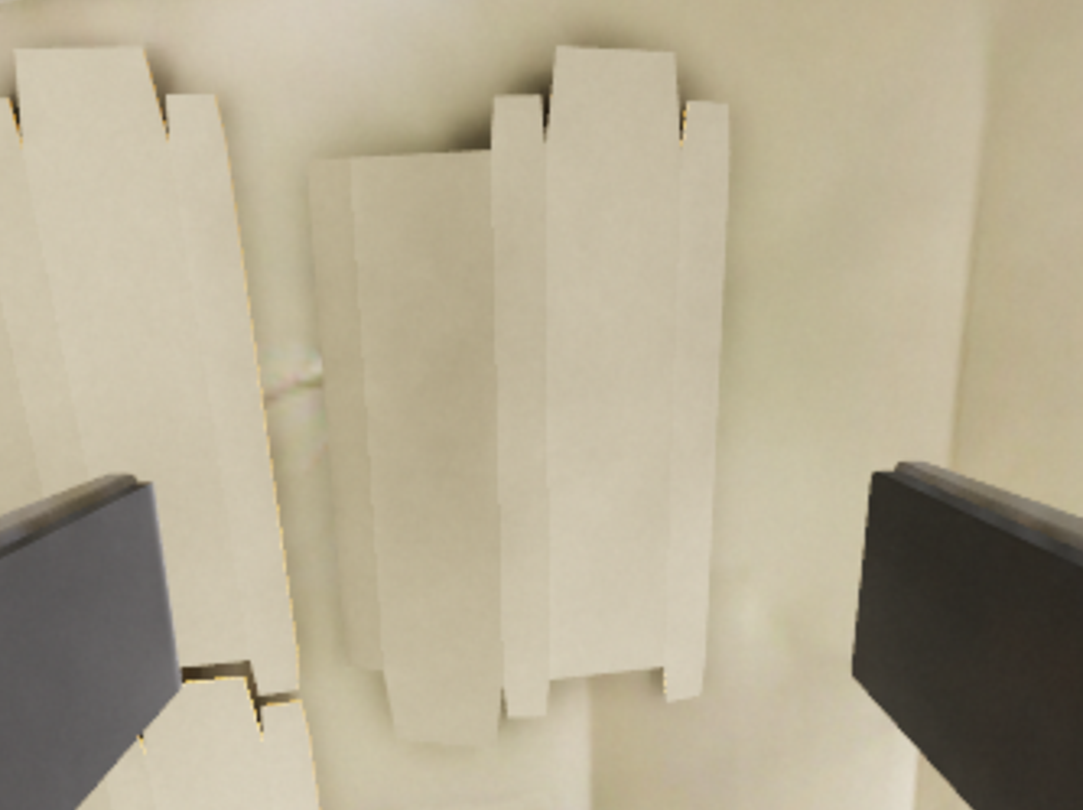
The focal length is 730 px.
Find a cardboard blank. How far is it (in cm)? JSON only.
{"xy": [482, 323], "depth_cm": 14.0}
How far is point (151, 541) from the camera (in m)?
0.09
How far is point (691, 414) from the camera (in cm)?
15.0
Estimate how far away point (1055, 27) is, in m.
0.14
